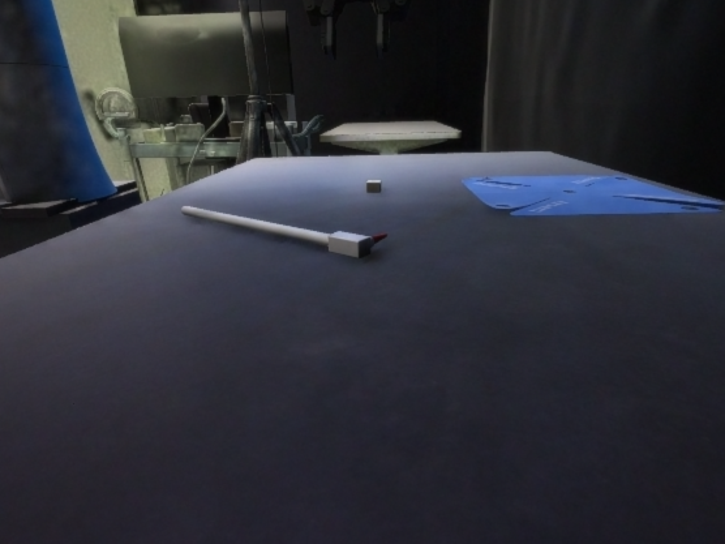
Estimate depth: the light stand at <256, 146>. The depth of the light stand at <256, 146> is 99.9 cm.
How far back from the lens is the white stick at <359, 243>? The camera sees the white stick at <359, 243> at a depth of 28.0 cm.
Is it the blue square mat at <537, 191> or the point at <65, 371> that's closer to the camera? Of the blue square mat at <537, 191> and the point at <65, 371>, the one in front from the camera's view is the point at <65, 371>.
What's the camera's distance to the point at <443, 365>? Measured from the camera, the point at <443, 365> is 16.4 cm away.
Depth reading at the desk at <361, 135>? The z-distance from the camera to the desk at <361, 135> is 180.8 cm.
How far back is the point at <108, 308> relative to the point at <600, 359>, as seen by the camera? From the camera, the point at <108, 308> is more distant than the point at <600, 359> by 5.9 cm.
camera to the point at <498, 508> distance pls The point at <498, 508> is at a depth of 10.5 cm.
